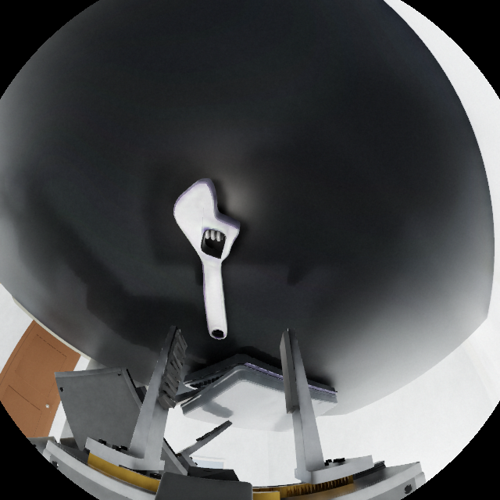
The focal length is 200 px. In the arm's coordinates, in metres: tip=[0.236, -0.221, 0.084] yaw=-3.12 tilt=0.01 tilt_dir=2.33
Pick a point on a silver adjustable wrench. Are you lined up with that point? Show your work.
Silver adjustable wrench: pixel (196, 211)
Where the gripper would land: (235, 289)
Error right in the image ≈ -0.020 m
Error up in the image ≈ 0.069 m
Image right, in the arm's axes = (cos(yaw), sin(yaw)) = (cos(-3.12), sin(-3.12)) = (-1.000, -0.022)
Image up, in the arm's axes = (-sin(yaw), cos(yaw)) = (0.022, -1.000)
Move = error right × image right + error up × image up = -0.020 × (-1.000, -0.022) + 0.069 × (0.022, -1.000) = (0.022, -0.069) m
Goal = tip + move = (0.236, -0.221) + (0.022, -0.069) = (0.258, -0.290) m
Length of the move = √(0.022² + (-0.069)²) = 0.072 m
Lined up (within 0.02 m)? 0.072 ≥ 0.02, so no
